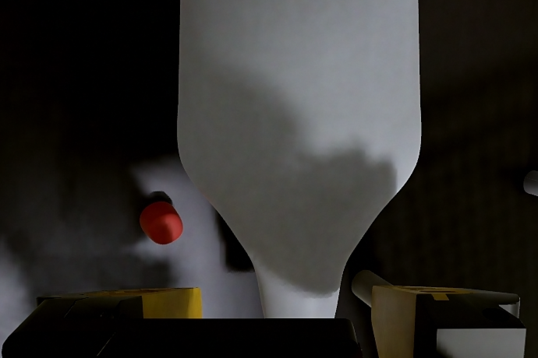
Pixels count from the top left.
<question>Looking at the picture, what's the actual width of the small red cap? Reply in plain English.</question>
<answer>Looks like 0.6 in.</answer>
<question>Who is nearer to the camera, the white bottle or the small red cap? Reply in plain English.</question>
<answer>Going with the white bottle.</answer>
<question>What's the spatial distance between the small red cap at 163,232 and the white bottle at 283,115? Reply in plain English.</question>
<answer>My estimate is 3.4 in.</answer>
